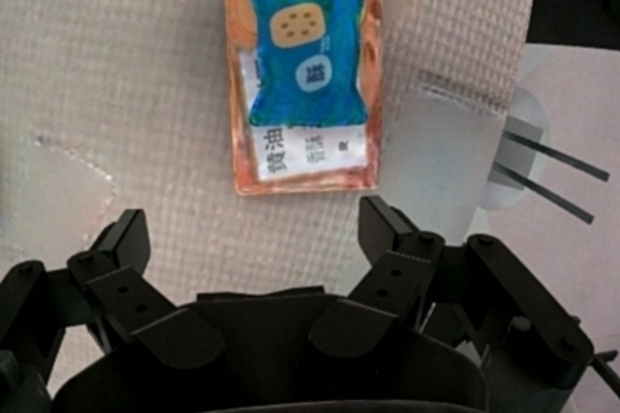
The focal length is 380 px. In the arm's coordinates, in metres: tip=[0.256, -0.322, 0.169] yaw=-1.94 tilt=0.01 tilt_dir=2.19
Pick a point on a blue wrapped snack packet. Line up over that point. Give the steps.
Blue wrapped snack packet: pixel (326, 0)
Going straight down, the gripper lands at: (248, 159)
Offset right in the picture ~ 0.047 m
Offset up in the picture ~ 0.095 m
Picture right, in the arm's axes = (cos(yaw), sin(yaw)) = (cos(-1.94), sin(-1.94)) = (-0.361, -0.933)
Picture up, in the arm's axes = (-sin(yaw), cos(yaw)) = (0.933, -0.361)
Move = offset right * picture right + offset up * picture up = 0.047 * (-0.361, -0.933) + 0.095 * (0.933, -0.361) = (0.072, -0.078) m
New position = tip + move = (0.256, -0.322) + (0.072, -0.078) = (0.328, -0.400) m
Distance to move = sqrt(0.072**2 + (-0.078)**2) = 0.106 m
Lined up before moving (within 0.02 m)? 0.106 >= 0.02, so no
